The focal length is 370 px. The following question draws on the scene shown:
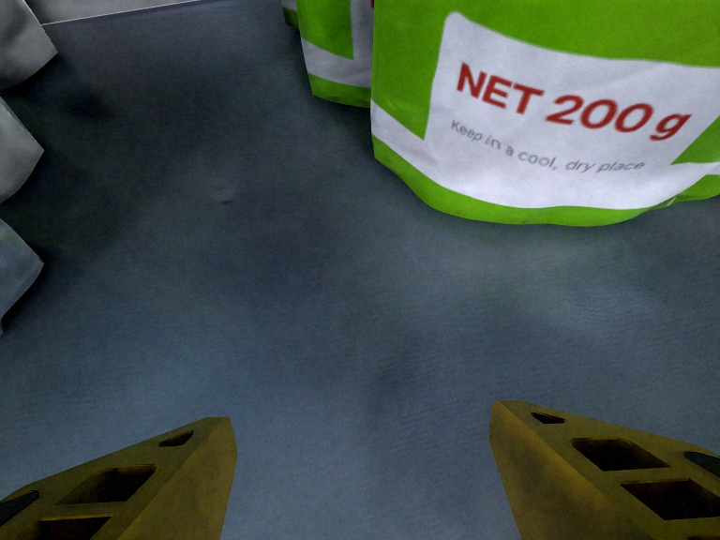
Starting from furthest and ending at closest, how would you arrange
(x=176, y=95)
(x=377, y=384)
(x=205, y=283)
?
(x=176, y=95) → (x=205, y=283) → (x=377, y=384)

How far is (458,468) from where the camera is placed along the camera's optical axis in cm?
13.8

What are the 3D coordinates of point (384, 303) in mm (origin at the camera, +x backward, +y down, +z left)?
(-167, 15, -11)

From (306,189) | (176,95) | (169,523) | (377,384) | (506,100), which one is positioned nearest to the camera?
(169,523)

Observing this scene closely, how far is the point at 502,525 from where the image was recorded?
0.429ft

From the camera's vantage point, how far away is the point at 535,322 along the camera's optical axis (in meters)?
0.163

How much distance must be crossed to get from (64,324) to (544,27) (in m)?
0.217

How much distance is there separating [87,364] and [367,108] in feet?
0.640

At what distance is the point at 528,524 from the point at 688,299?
0.152m

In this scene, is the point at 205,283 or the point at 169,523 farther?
the point at 205,283

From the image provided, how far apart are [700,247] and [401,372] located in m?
0.160

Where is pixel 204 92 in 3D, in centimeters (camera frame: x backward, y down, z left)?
(-22.8, -11.1, 9.7)

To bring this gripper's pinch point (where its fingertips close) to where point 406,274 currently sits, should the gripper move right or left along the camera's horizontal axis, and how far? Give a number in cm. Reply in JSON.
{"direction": "right", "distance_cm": 2.1}

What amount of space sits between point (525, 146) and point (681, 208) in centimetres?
11.4

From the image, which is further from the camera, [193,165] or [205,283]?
[193,165]

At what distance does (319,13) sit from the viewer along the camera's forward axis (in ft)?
0.579

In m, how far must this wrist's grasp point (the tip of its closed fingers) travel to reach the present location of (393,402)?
0.061

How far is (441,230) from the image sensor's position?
18.4 centimetres

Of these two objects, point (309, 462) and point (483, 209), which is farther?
point (483, 209)

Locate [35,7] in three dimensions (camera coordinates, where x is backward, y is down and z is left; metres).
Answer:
(-0.281, -0.201, 0.250)

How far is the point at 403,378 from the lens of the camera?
153mm

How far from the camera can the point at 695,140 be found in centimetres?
13.4

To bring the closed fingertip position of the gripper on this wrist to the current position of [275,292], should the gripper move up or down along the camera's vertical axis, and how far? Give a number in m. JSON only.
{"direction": "up", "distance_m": 0.028}

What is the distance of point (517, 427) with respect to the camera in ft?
0.254

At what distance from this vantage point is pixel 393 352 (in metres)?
0.157

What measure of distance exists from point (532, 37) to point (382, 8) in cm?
5.6

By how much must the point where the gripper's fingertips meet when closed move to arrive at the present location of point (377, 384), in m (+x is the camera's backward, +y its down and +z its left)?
(-0.061, 0.009, -0.006)
